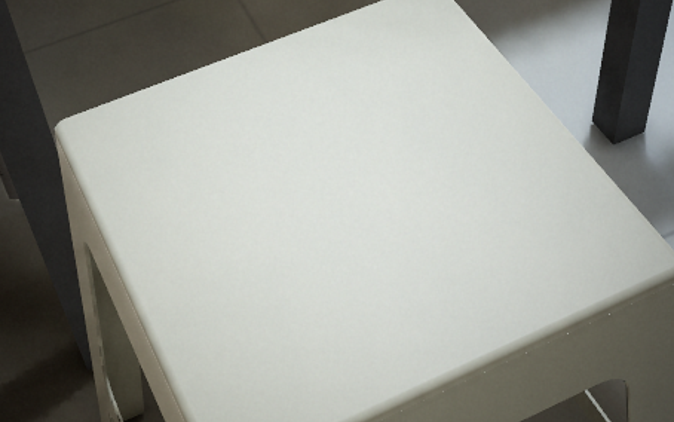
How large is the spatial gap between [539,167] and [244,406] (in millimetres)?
234

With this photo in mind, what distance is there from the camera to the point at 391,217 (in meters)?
0.693

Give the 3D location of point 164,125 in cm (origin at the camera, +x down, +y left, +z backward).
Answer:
(-5.5, 11.2, -75.1)

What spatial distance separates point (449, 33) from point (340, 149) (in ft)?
0.413

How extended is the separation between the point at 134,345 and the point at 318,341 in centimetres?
14.2

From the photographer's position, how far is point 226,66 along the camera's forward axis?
0.783 metres

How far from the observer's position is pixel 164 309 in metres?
0.660

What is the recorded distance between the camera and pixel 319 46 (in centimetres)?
79.0

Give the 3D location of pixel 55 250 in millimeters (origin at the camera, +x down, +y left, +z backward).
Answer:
(35, 246, -1018)

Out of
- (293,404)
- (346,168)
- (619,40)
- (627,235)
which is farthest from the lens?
(619,40)

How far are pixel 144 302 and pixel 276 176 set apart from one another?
0.117 meters

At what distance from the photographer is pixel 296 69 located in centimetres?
77.7

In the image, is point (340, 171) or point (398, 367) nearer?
point (398, 367)

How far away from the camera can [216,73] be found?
779 millimetres

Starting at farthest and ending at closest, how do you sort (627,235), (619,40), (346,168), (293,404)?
(619,40) → (346,168) → (627,235) → (293,404)

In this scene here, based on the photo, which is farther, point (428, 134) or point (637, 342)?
point (428, 134)

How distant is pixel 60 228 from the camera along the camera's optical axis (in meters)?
1.001

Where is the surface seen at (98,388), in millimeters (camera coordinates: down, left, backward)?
(156, 210, -1032)

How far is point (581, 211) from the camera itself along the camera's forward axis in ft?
2.258

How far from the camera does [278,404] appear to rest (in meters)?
0.618

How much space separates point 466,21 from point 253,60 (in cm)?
14.9

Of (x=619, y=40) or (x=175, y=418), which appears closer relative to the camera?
(x=175, y=418)

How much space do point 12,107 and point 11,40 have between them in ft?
0.210
